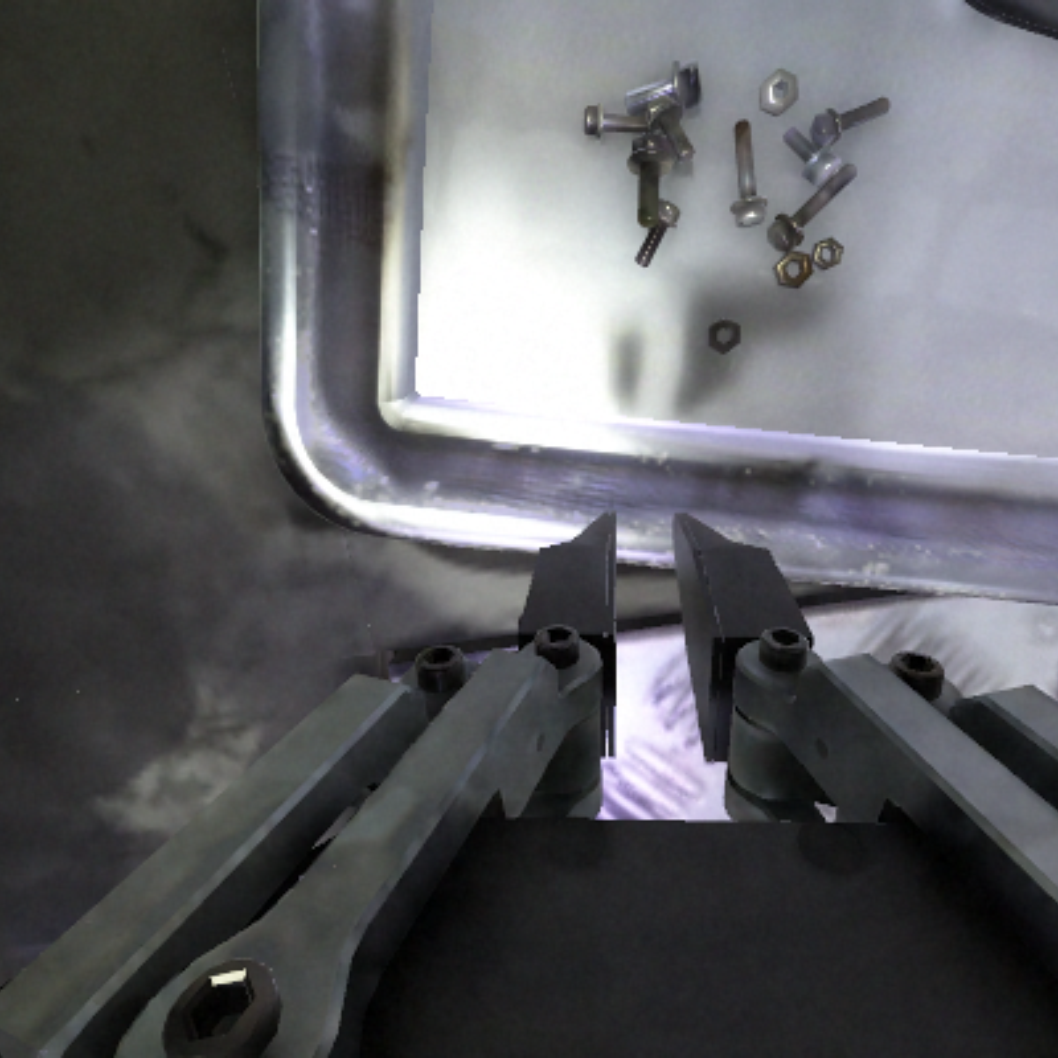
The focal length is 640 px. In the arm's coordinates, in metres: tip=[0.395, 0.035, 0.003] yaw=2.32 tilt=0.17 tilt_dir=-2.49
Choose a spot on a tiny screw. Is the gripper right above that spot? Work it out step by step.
Tiny screw: at (784, 228)
Going straight down, the gripper lands at: (638, 499)
Error right in the image ≈ 0.034 m
Error up in the image ≈ 0.066 m
Image right, in the arm's axes = (cos(yaw), sin(yaw)) = (cos(2.32), sin(2.32)) = (-0.681, 0.732)
Image up, in the arm's axes = (-sin(yaw), cos(yaw)) = (-0.732, -0.681)
Move = error right × image right + error up × image up = 0.034 × (-0.681, 0.732) + 0.066 × (-0.732, -0.681) = (-0.071, -0.020) m
New position = tip + move = (0.395, 0.035) + (-0.071, -0.020) = (0.324, 0.015) m
Length of the move = √((-0.071)² + (-0.020)²) = 0.074 m
Lined up (within 0.02 m)? 0.074 ≥ 0.02, so no
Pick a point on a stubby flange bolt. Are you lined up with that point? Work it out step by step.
Stubby flange bolt: at (681, 91)
Going straight down, the gripper lands at: (638, 499)
Error right in the image ≈ 0.009 m
Error up in the image ≈ 0.094 m
Image right, in the arm's axes = (cos(yaw), sin(yaw)) = (cos(2.32), sin(2.32)) = (-0.681, 0.732)
Image up, in the arm's axes = (-sin(yaw), cos(yaw)) = (-0.732, -0.681)
Move = error right × image right + error up × image up = 0.009 × (-0.681, 0.732) + 0.094 × (-0.732, -0.681) = (-0.075, -0.057) m
New position = tip + move = (0.395, 0.035) + (-0.075, -0.057) = (0.320, -0.022) m
Length of the move = √((-0.075)² + (-0.057)²) = 0.094 m
Lined up (within 0.02 m)? 0.094 ≥ 0.02, so no
